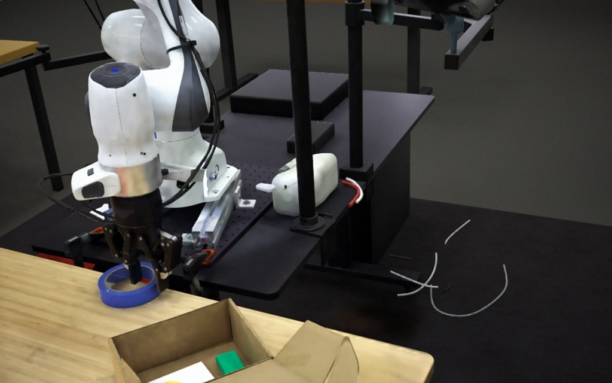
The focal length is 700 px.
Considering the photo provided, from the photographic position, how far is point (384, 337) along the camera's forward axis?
2.320 meters

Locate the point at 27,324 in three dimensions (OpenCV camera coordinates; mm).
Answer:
(-428, 204, 1075)

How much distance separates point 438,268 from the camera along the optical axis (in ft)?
8.776

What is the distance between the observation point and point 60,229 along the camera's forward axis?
5.095ft

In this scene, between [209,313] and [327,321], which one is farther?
[327,321]

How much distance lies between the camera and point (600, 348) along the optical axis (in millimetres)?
2208

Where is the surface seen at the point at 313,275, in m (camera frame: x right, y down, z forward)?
(0.029, 0.322, 2.682)

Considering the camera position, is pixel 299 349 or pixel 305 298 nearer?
pixel 299 349

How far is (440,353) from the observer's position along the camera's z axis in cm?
222.8

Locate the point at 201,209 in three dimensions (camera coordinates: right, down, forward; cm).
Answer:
(-23.6, 4.1, 157.0)

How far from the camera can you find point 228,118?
7.072ft

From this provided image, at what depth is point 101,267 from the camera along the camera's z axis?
1.477 meters

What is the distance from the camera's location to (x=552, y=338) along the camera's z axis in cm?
226.6

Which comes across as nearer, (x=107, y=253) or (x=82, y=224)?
(x=107, y=253)

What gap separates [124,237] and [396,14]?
755 millimetres

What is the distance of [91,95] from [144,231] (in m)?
0.223

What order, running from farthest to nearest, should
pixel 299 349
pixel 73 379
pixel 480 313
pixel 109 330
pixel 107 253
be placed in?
1. pixel 480 313
2. pixel 107 253
3. pixel 109 330
4. pixel 73 379
5. pixel 299 349

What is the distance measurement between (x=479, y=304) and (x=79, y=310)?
1.673 m

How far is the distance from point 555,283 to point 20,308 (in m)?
1.978

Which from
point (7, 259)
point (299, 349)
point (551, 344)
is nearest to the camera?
point (299, 349)

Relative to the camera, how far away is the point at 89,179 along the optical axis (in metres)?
1.001

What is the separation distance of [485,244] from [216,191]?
5.334 ft

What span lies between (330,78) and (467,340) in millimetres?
965
